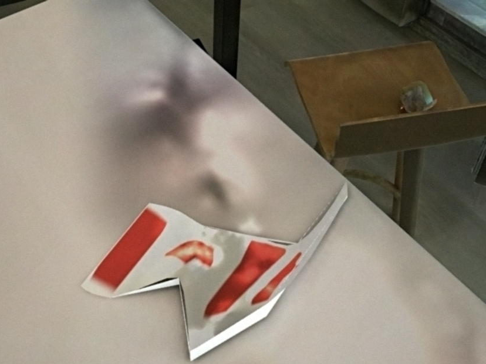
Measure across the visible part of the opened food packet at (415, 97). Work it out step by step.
Physical span ≈ 6.4 cm
Edges: (400, 105), (428, 91)
Span in pixels = √((428 - 400)² + (105 - 91)²) = 31 px
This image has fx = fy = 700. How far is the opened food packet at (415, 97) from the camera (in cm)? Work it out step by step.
Distance = focal length × physical span / span in pixels = 700 × 6.4 / 31 = 144.5 cm
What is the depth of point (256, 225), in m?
0.904
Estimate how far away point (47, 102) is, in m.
1.059
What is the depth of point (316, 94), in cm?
152.5
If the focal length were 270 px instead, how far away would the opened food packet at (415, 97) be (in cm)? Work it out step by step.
Distance = focal length × physical span / span in pixels = 270 × 6.4 / 31 = 55.7 cm
